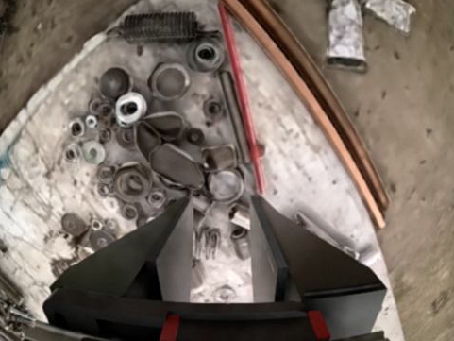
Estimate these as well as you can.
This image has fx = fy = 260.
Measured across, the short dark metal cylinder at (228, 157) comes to 20 millimeters.
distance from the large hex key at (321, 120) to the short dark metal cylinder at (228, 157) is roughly 64 millimeters
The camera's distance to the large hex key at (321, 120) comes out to 155 millimeters.
